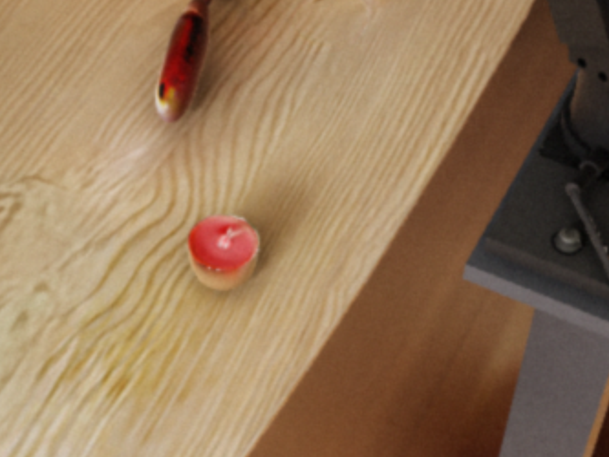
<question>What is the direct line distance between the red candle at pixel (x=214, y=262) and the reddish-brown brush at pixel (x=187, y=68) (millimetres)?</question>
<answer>128 millimeters.</answer>
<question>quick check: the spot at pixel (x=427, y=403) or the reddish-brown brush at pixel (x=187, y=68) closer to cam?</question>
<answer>The reddish-brown brush at pixel (x=187, y=68).</answer>
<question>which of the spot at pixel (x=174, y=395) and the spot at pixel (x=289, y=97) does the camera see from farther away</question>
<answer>The spot at pixel (x=289, y=97).</answer>
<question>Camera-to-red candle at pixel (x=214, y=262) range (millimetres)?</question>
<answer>780 millimeters.</answer>
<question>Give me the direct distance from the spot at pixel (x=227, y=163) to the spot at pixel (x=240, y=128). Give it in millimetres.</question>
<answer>26 millimeters.</answer>
